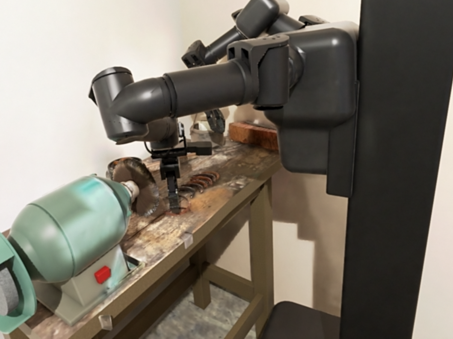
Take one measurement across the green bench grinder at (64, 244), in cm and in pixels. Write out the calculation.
True span ~ 26.6 cm
Endpoints: (43, 195), (93, 309)
Span in pixels = sqrt((93 - 43)**2 + (309 - 195)**2) = 124 px
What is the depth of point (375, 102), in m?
0.77
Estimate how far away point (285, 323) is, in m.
1.42
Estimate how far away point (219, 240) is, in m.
2.03
